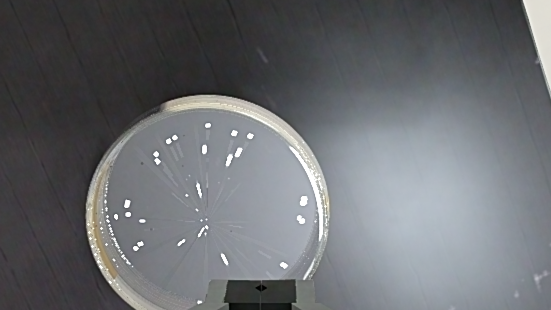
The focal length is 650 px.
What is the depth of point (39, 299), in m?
0.279
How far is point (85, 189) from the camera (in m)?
0.271
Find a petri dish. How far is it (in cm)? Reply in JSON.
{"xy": [161, 203], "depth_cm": 25.1}
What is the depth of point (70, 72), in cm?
26.2
